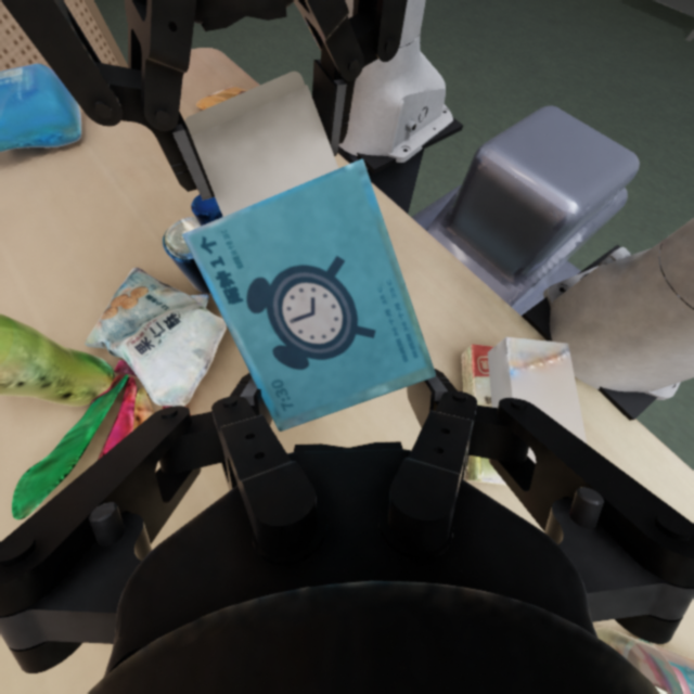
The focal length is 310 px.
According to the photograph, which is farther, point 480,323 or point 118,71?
point 480,323

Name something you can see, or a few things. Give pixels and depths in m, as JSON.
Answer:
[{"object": "green bottle", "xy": [49, 367], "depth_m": 0.292}, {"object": "blue box", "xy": [360, 335], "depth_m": 0.118}, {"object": "silver white snack bag", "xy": [172, 344], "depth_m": 0.337}, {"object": "colourful feather shuttlecock", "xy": [75, 444], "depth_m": 0.308}]

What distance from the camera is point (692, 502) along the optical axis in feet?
1.083

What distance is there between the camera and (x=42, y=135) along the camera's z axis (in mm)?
489

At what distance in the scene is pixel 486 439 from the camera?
0.106 m

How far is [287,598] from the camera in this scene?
28 millimetres

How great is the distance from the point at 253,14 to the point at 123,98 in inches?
2.24

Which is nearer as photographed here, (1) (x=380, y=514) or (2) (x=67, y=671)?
(1) (x=380, y=514)

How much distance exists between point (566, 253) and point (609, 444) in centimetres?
36.9

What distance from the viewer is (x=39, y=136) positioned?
489 millimetres

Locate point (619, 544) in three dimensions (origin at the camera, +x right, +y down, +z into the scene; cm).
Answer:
(5.7, 4.2, 6.5)

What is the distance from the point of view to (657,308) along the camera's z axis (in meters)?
0.281

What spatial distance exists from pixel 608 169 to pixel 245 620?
0.691 meters

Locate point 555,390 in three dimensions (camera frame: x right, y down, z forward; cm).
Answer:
(19.9, 4.2, 29.3)

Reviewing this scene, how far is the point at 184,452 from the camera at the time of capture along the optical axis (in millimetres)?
101

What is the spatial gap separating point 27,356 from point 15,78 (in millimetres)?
516

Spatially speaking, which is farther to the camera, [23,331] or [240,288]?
[23,331]

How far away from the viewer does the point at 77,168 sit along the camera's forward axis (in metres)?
0.510
